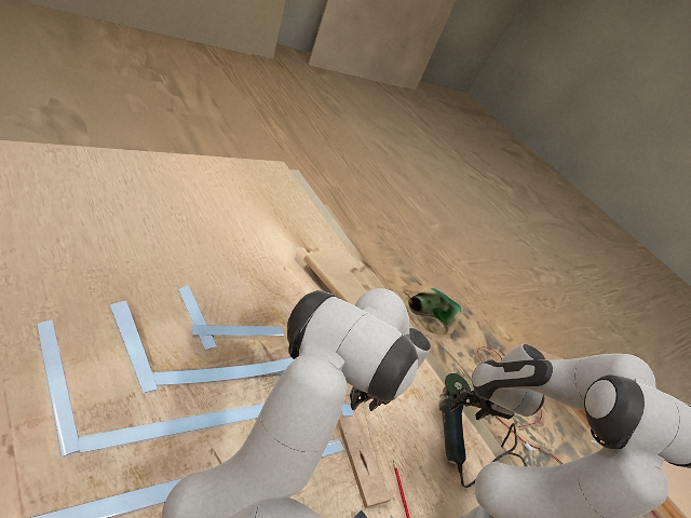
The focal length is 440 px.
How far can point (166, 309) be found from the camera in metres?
1.32

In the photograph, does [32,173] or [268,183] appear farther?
[268,183]

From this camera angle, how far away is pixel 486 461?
4.623ft

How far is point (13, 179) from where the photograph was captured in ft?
4.67

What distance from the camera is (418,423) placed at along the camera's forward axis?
1.40 metres

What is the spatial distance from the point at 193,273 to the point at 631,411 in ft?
4.04

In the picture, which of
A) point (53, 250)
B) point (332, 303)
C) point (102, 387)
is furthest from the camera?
point (53, 250)

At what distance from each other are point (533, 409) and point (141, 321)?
1.08 meters

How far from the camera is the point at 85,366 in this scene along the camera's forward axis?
110.3 centimetres

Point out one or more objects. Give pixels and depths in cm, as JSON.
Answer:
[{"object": "wooden board", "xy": [369, 479], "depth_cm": 118.3}, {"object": "long light-blue strip", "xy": [217, 371], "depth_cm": 123.6}, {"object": "dark angle grinder", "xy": [451, 450], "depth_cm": 132.5}, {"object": "long blue strip", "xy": [95, 441], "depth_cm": 99.0}]

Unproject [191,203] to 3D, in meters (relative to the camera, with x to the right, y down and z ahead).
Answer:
(-0.592, -0.214, 1.699)

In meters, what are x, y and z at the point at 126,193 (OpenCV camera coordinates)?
(-0.788, -0.235, 1.592)

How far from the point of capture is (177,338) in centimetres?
126.5

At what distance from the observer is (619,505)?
72.4cm

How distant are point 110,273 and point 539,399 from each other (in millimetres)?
1247

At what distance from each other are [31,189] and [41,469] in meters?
0.92

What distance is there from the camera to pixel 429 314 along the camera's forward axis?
2073 millimetres

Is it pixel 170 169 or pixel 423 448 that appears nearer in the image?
pixel 423 448
